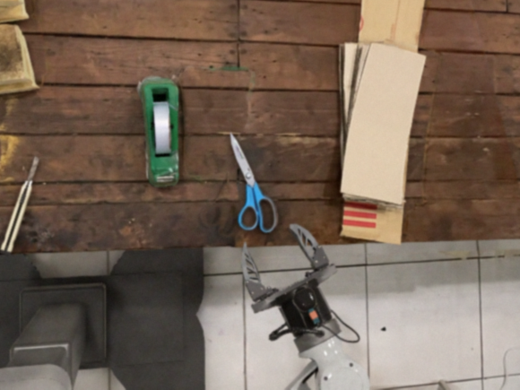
> I want to know how far the cream foam block @ 4,61 is from the beige card @ 387,143. Write numbers in words.
seventy-four centimetres
> What is the longest dimension of the beige card @ 387,143? Write numbers in words.
thirty-two centimetres
> Work out which of the cream foam block @ 4,61 and the beige card @ 387,143 is closer to the camera.
the cream foam block
